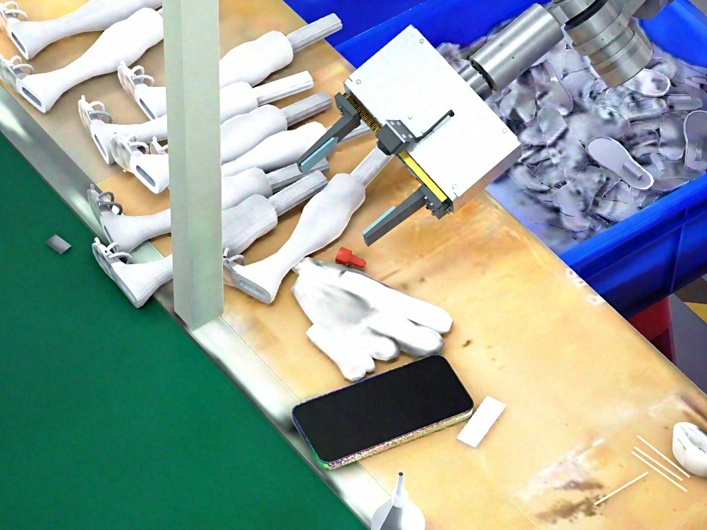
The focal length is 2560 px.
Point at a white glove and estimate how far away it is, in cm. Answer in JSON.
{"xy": [342, 310], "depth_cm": 240.5}
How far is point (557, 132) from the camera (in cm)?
281.1
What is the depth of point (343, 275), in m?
2.43
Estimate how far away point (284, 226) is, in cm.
249.3
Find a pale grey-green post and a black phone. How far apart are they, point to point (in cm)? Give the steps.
Pale grey-green post: pixel (195, 39), depth ≈ 212.4 cm
Black phone: pixel (355, 430), depth ≈ 231.8 cm
Gap in the image plane ≈ 36.1 cm
Depth gap = 231.8 − 212.4 = 19.4 cm
Total distance = √(gap in the image plane² + depth gap²) = √(36.1² + 19.4²) = 41.0 cm
